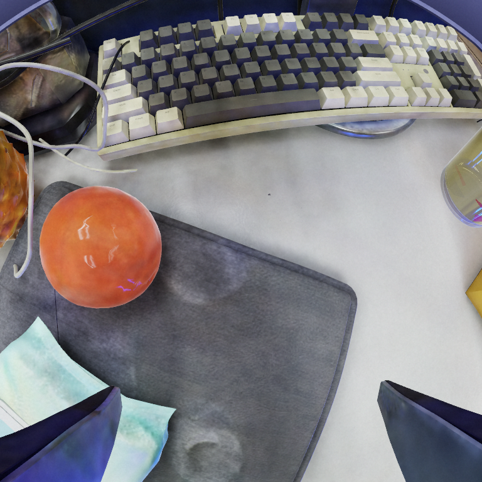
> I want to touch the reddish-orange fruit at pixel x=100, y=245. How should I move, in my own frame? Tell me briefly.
0.073 metres left, 0.041 metres up and 0.064 metres forward, gripper frame.
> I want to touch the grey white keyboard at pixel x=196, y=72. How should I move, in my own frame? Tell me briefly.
0.039 metres left, 0.177 metres up and 0.192 metres forward, gripper frame.
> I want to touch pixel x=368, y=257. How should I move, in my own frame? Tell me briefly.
0.106 metres right, 0.015 metres up and 0.153 metres forward, gripper frame.
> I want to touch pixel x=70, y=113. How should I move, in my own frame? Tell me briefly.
0.163 metres left, 0.148 metres up and 0.194 metres forward, gripper frame.
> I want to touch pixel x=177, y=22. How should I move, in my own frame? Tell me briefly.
0.072 metres left, 0.278 metres up and 0.267 metres forward, gripper frame.
